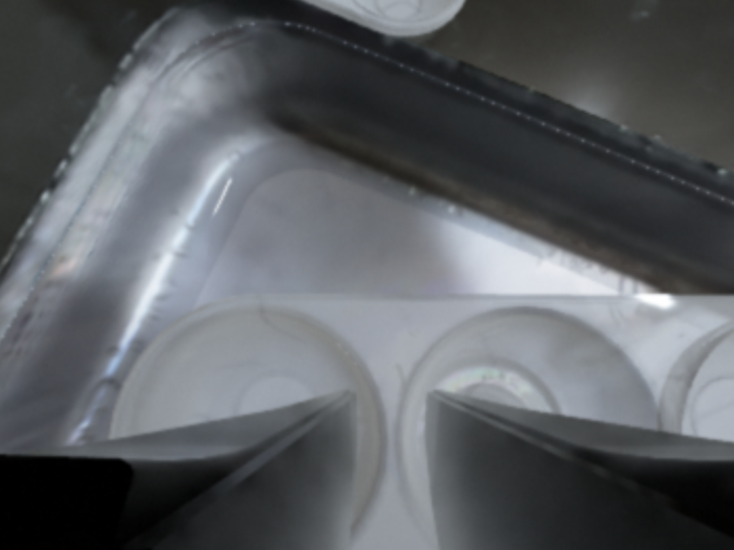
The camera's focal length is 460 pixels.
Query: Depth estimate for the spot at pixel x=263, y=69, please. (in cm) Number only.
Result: 24.6
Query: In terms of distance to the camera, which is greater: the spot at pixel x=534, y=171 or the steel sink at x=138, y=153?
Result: spot at pixel x=534, y=171
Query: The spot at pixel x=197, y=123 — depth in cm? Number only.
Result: 25.5
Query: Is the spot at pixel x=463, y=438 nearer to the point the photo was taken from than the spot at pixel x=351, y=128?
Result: Yes.
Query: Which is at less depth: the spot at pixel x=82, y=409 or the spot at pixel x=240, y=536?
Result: spot at pixel x=240, y=536
